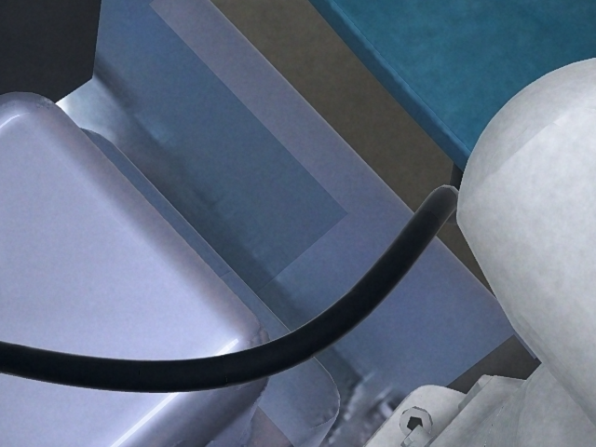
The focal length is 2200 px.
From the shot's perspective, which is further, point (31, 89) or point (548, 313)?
point (31, 89)

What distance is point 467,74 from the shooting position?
1192 millimetres

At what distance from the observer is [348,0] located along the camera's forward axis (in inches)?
47.11

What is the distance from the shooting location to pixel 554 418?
2.890ft

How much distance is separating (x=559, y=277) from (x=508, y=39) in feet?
1.517

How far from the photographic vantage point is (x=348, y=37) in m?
1.206

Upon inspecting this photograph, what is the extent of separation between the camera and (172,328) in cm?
109.3

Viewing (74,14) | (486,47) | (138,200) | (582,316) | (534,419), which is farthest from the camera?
(74,14)

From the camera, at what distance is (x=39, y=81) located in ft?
4.754

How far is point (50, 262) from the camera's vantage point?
1096 mm

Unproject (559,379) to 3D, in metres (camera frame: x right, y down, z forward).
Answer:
(0.093, 0.056, 0.786)

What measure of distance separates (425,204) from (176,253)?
0.501 ft

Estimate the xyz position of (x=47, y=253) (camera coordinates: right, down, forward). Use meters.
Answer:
(-0.125, 0.015, 1.097)

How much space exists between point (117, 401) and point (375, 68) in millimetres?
250

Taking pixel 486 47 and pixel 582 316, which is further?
pixel 486 47

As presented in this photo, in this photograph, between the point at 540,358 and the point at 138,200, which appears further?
the point at 138,200

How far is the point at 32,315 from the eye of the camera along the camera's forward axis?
1086 millimetres

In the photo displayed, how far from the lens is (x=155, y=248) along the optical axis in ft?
3.630

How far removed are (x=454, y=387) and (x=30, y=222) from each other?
230 mm

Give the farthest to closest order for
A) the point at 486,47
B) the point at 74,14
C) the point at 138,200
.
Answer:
the point at 74,14 > the point at 486,47 > the point at 138,200

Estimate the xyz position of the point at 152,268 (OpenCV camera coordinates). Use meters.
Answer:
(-0.073, 0.023, 1.101)

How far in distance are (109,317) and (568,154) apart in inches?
15.39

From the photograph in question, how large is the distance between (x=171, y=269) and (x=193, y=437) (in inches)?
3.34
